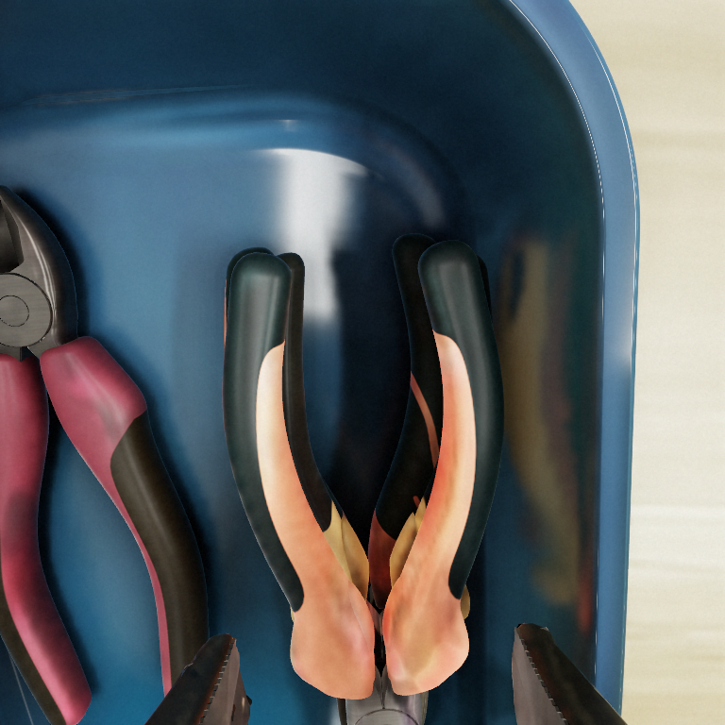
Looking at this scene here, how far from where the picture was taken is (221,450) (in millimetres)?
143

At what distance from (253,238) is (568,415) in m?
0.083

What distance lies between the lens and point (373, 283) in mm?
133

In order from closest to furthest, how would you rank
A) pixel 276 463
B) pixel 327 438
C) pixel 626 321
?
pixel 626 321, pixel 276 463, pixel 327 438

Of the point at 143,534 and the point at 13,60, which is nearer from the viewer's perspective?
the point at 13,60

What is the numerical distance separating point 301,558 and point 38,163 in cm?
10.8

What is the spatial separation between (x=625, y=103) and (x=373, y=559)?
129mm

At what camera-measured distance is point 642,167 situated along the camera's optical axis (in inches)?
5.13

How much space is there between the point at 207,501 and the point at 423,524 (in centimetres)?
6.7

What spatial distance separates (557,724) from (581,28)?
0.090 m

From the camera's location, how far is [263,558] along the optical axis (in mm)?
152

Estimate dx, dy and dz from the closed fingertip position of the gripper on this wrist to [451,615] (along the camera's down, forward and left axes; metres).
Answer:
(0.001, 0.017, -0.016)

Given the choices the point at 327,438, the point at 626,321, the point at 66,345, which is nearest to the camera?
the point at 626,321

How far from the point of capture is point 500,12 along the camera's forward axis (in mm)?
68

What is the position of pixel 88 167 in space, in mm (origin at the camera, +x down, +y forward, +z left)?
(-46, 124, 64)

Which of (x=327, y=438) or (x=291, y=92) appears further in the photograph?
(x=327, y=438)

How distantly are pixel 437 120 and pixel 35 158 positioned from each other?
0.092 m

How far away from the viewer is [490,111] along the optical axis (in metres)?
0.089

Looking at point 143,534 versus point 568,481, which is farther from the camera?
point 143,534

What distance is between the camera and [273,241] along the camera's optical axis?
129mm

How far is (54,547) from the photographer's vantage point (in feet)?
0.491

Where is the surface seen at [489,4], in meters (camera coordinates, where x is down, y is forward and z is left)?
(-0.046, 0.068, -0.016)

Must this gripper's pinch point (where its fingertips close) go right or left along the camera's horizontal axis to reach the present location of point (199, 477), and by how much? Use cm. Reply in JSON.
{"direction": "left", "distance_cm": 4.7}

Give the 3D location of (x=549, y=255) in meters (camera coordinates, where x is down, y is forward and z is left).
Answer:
(-0.018, 0.088, -0.031)

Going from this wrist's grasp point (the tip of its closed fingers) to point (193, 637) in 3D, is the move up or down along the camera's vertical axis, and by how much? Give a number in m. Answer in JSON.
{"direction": "down", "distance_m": 0.025}

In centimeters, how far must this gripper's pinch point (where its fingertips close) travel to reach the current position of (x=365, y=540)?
6.0

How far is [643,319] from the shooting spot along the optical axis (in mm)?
140
